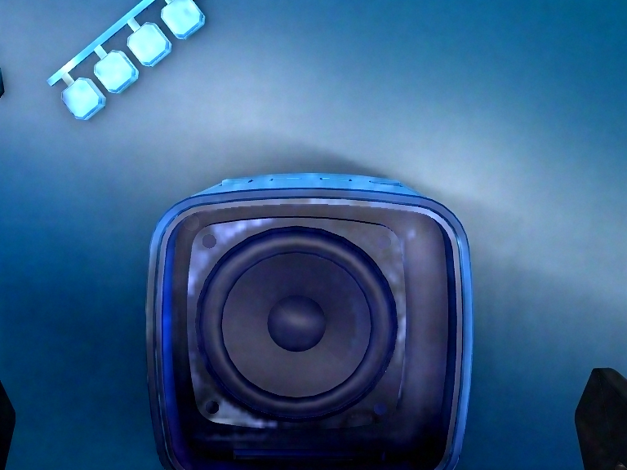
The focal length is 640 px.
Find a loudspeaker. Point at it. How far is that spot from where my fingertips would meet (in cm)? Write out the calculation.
Where the fingertips would meet: pixel (294, 390), depth ≈ 11.0 cm
Loudspeaker: pixel (254, 349), depth ≈ 15.5 cm
Ahead = object depth - fingertip depth = 15.5 - 11.0 = 4.5 cm
Right of the fingertips ≈ -1.1 cm
Down from the fingertips ≈ 0.1 cm
Distance = sqrt(ahead^2 + right^2 + down^2) = sqrt(4.5^2 + (-1.1)^2 + 0.1^2) = 4.6 cm
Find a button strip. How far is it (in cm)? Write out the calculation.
Position in the image: (84, 100)
Edge pixels: (97, 38), (134, 81)
Size in pixels = sqrt((134 - 97)^2 + (81 - 38)^2) = 57 px
Real size ≈ 1.7 cm
Distance from the camera = focal length * real size / size in pixels = 640 * 1.7 / 57 = 19.1 cm
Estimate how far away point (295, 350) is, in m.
0.15
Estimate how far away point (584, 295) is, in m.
0.21
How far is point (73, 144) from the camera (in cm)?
20.3
